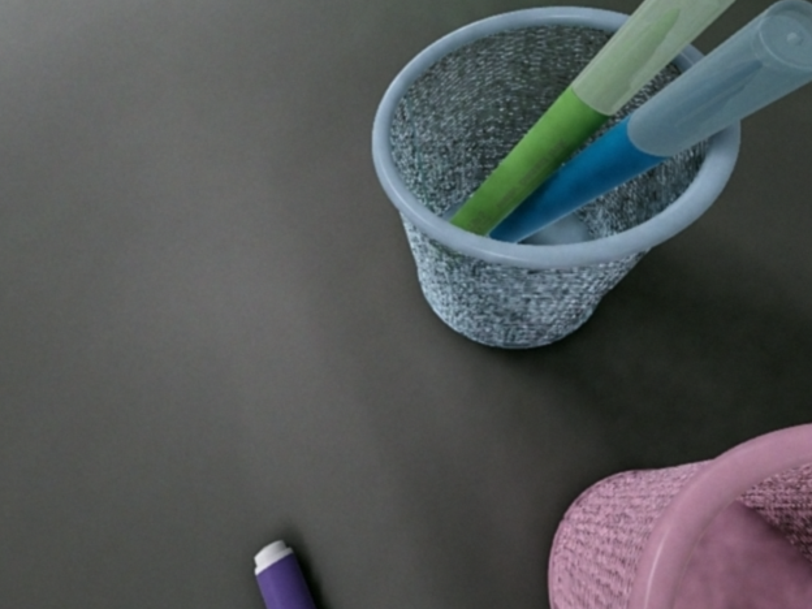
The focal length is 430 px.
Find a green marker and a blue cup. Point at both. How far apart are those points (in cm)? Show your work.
Green marker: at (506, 191), depth: about 15.4 cm
Blue cup: at (509, 281), depth: about 11.6 cm
Gap across the image: about 3.3 cm
Depth gap = 15.4 - 11.6 = 3.8 cm
Total distance = sqrt(gap across the image^2 + depth gap^2) = sqrt(3.3^2 + 3.8^2) = 5.0 cm
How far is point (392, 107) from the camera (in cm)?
13.0
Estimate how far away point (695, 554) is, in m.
0.14
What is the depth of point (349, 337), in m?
0.20
